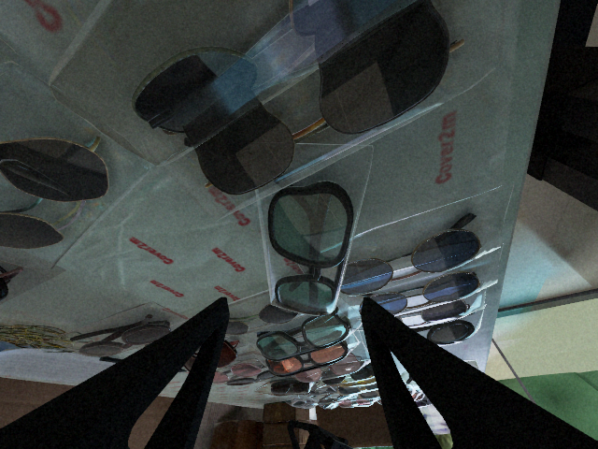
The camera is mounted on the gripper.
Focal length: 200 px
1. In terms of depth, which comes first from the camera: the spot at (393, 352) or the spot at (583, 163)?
I'd say the spot at (393, 352).
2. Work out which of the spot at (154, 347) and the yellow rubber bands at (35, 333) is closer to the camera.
Going with the spot at (154, 347).
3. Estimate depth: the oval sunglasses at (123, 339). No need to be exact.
Its depth is about 26 centimeters.
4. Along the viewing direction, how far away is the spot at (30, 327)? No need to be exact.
Roughly 28 centimeters.
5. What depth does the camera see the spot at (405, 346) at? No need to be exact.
7 centimeters.
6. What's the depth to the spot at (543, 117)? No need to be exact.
Its depth is about 28 centimeters.
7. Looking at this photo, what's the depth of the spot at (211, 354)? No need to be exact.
The camera is 9 centimeters from the spot at (211, 354).
